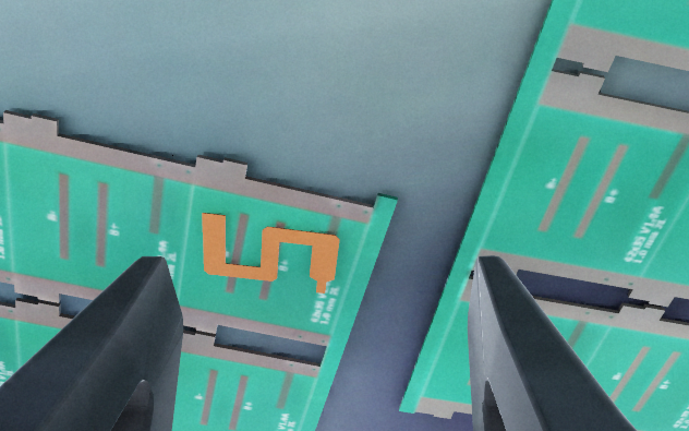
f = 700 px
Give me the depth of the orange flat cable at column 321, row 262. Tell me briefly.
Looks like 14.9 centimetres.

What's the length of the vector from the orange flat cable at column 321, row 262 to the point at column 451, row 104? Tell me briefly.
Best guess: 4.4 centimetres.

Say whether the point at column 227, row 218 sits closer to the lens than the point at column 159, row 344 does.
no

I need the actual distance from the point at column 266, row 304 to the point at column 159, row 344, not the on-screen one. Tell me briefly.
Somewhere around 7.2 centimetres.

